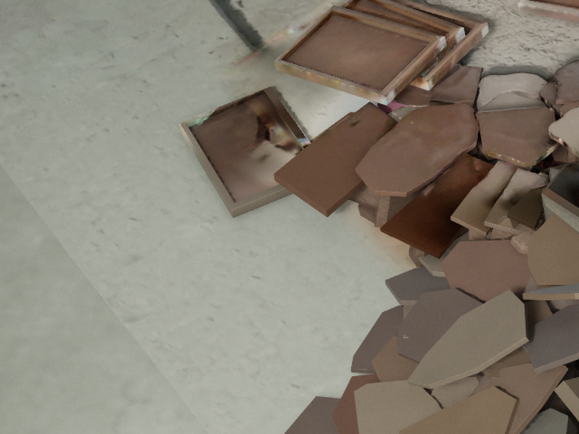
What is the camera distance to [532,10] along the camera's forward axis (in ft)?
9.440

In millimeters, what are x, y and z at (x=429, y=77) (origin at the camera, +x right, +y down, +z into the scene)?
(177, -177, 2761)

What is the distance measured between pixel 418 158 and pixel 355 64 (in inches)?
8.04

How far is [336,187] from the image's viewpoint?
263.0 centimetres

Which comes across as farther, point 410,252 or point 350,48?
point 350,48

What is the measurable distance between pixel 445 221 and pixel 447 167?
7.9 cm

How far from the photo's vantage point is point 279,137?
2763 millimetres

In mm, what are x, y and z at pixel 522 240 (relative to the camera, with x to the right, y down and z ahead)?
(266, 27, 2493)

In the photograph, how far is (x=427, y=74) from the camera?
276.6 cm

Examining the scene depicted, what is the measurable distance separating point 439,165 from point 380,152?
7.5 cm

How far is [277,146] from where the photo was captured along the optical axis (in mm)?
2752

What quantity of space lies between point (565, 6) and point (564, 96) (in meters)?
0.212

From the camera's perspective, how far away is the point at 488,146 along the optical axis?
8.608 ft

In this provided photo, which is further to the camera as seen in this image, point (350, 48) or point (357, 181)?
point (350, 48)

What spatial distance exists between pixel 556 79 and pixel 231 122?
41.7 centimetres

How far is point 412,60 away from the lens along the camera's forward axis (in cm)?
275.7

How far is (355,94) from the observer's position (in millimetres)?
2737

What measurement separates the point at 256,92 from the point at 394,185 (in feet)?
1.000

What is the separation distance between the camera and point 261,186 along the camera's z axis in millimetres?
2705

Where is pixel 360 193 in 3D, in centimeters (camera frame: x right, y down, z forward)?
(8.7, -2.9, 266.5)
